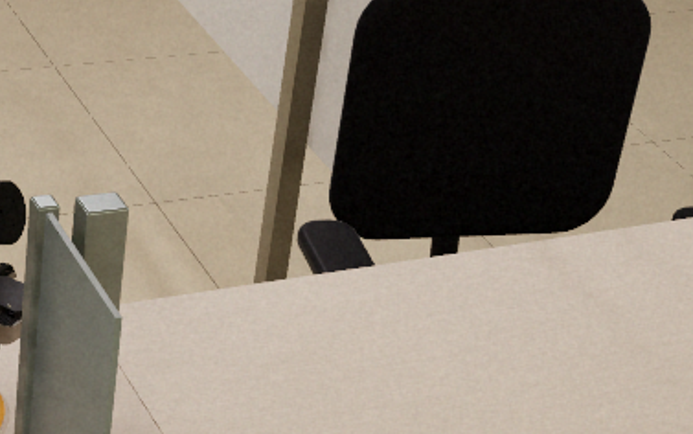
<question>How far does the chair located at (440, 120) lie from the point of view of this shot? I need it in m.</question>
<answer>About 2.84 m.</answer>
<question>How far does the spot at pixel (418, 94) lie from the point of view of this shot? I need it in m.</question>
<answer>About 2.81 m.</answer>
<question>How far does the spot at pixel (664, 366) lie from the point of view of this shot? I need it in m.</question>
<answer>About 2.31 m.</answer>
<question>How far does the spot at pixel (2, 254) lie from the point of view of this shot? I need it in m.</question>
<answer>About 3.69 m.</answer>
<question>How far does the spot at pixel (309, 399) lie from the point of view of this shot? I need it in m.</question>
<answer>About 2.15 m.</answer>
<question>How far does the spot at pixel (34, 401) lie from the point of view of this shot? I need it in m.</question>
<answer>About 1.68 m.</answer>
